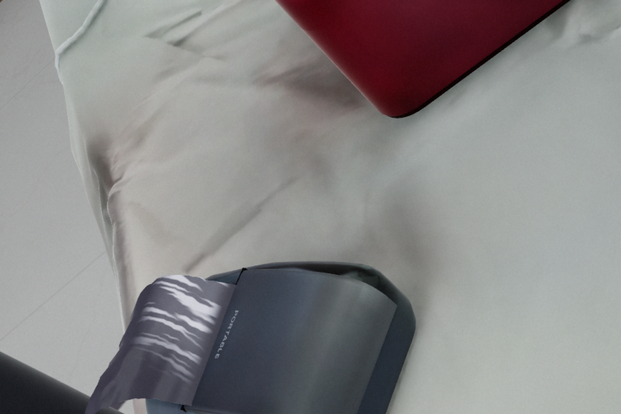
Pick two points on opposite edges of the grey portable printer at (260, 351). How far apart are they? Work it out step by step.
True span ≈ 12.5 cm
Edge pixels: (131, 315), (393, 390)
Span in pixels = √((393 - 131)² + (390 - 315)²) = 273 px
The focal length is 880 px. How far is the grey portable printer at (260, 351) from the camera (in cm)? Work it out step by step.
Distance from the camera = focal length × true span / span in pixels = 880 × 12.5 / 273 = 40.3 cm
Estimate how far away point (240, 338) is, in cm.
38.3
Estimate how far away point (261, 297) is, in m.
0.39
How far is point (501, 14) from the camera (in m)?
0.44
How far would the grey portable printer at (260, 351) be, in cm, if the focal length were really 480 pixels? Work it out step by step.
Distance from the camera = focal length × true span / span in pixels = 480 × 12.5 / 273 = 22.0 cm
